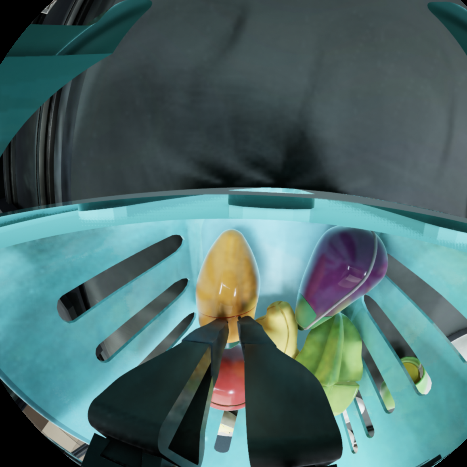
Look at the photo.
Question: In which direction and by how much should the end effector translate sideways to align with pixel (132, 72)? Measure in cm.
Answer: left: 7.5 centimetres

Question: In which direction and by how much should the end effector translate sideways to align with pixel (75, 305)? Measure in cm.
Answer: left: 19.7 centimetres

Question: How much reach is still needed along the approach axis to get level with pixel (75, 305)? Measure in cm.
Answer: approx. 4.1 centimetres

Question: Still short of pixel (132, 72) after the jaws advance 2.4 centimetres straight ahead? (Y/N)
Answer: Y

